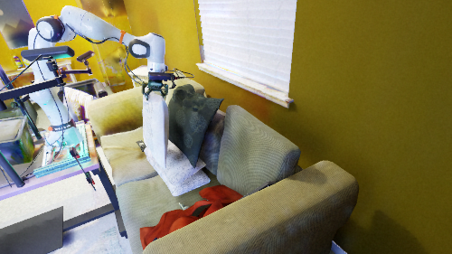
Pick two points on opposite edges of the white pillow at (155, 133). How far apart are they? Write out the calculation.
True size ≈ 39.2 cm
Edge pixels: (155, 93), (155, 160)
Size in pixels = 160 - 93 = 67 px
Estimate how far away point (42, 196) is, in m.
2.229
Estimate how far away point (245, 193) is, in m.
1.258
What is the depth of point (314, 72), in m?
1.181
